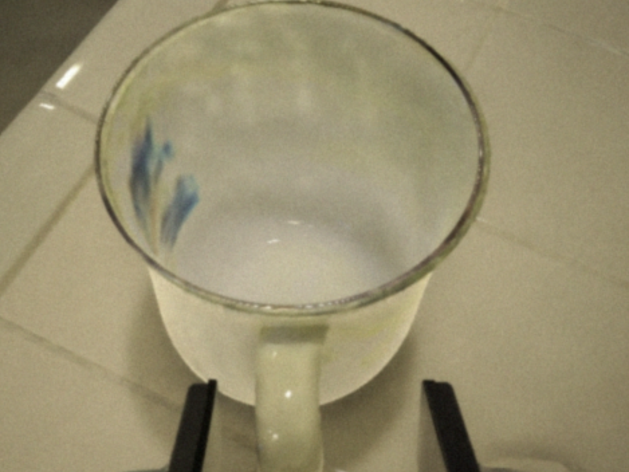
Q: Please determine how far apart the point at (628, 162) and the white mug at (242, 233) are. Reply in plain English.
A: ~15.5 cm
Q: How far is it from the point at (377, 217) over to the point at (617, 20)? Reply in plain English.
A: Estimated: 16.9 cm.
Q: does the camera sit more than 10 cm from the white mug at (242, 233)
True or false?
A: true
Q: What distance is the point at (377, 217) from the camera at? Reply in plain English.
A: The camera is 25.8 cm from the point at (377, 217).
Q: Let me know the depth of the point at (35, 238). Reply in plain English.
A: Its depth is about 27.7 cm.
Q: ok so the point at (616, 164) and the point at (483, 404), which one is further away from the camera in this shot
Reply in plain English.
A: the point at (616, 164)
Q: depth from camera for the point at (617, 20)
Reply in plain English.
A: 34.5 cm.
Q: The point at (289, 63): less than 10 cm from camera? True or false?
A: false
